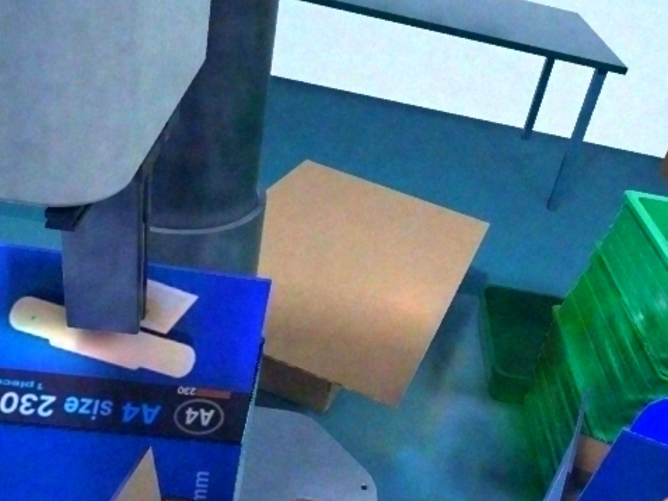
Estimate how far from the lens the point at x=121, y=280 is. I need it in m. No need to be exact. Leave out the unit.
0.3
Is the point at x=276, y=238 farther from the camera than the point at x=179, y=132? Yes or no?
yes
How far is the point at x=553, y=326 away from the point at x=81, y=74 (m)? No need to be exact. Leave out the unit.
1.7
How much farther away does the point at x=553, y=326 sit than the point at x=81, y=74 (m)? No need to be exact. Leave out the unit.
1.5
